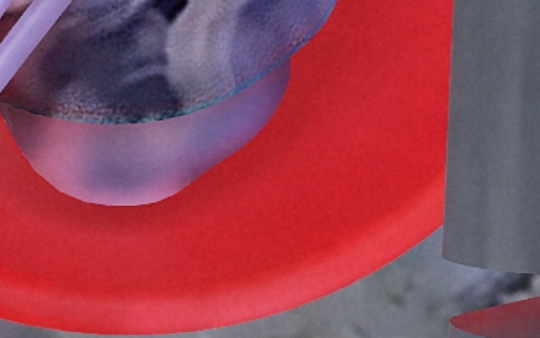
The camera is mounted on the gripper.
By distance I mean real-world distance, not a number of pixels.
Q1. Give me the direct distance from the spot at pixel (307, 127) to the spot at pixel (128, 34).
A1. 8.8 centimeters.

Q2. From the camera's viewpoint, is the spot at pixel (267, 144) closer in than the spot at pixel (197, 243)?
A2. No.

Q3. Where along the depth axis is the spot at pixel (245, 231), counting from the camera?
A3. 38.6 centimeters.

